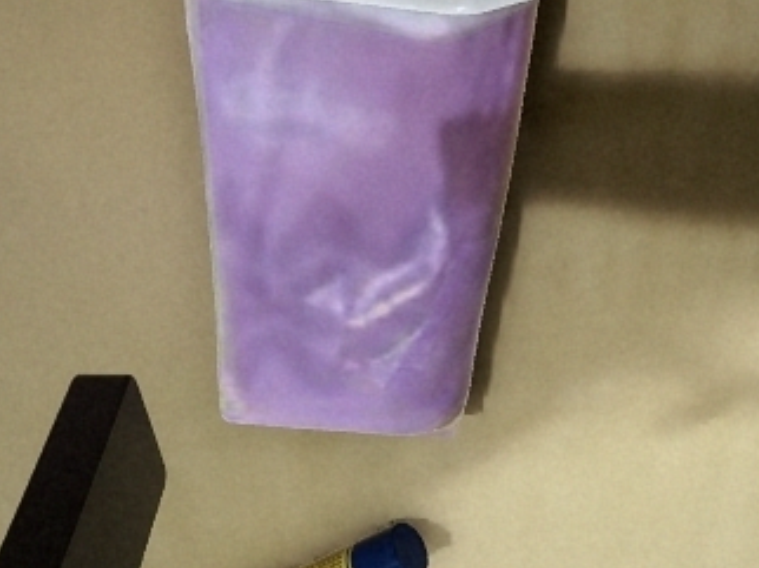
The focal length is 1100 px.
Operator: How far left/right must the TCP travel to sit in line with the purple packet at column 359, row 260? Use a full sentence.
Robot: The sideways correction needed to align the end effector with the purple packet is 2.6 cm to the left.
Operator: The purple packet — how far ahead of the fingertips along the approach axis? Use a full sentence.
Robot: The axial distance from the jaws to the purple packet is 5.4 cm.
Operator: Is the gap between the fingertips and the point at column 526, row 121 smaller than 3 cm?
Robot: No
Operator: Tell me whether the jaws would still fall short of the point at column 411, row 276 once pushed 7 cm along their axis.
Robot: No
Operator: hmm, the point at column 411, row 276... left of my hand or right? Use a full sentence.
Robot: The point at column 411, row 276 is positioned to the gripper's left.
